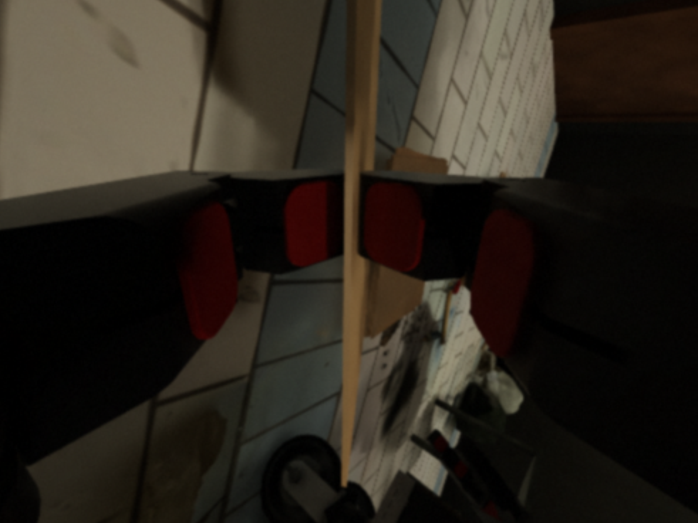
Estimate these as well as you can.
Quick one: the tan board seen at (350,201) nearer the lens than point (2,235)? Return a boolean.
False
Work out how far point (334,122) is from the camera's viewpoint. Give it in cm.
44.0
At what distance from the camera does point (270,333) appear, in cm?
44.9
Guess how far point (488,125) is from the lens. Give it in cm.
98.3
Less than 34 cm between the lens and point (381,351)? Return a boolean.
False
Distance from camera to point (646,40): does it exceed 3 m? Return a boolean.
False
